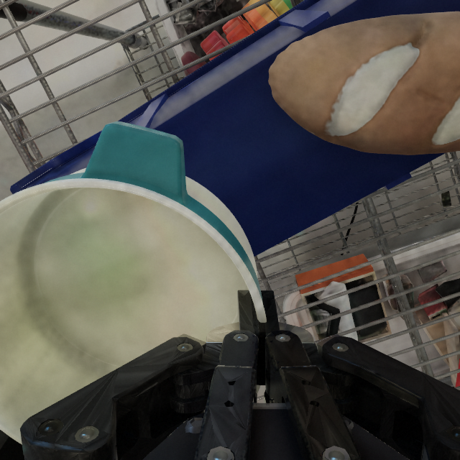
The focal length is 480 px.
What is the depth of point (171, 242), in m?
0.229
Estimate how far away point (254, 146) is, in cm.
27.4
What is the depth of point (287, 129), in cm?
27.0
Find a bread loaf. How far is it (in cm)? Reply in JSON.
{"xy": [362, 99], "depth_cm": 21.6}
